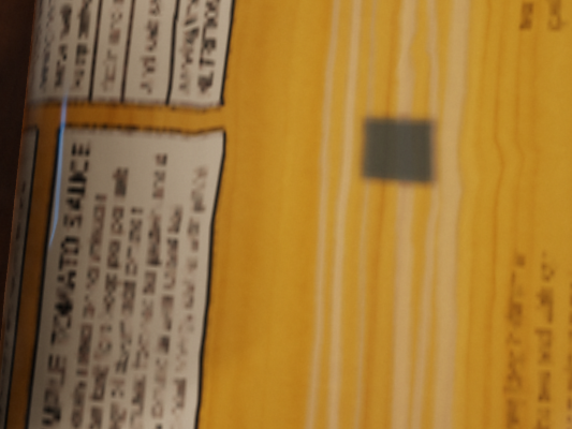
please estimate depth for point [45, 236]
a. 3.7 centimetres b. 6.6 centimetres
b
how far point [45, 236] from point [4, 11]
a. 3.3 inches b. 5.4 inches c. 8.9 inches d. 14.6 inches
c
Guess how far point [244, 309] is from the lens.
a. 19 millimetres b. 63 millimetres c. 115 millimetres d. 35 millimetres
b
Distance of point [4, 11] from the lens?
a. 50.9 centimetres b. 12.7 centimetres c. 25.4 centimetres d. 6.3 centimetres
c
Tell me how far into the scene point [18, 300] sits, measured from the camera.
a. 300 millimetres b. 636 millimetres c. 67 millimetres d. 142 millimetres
c
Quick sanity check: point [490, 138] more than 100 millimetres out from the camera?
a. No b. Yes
a
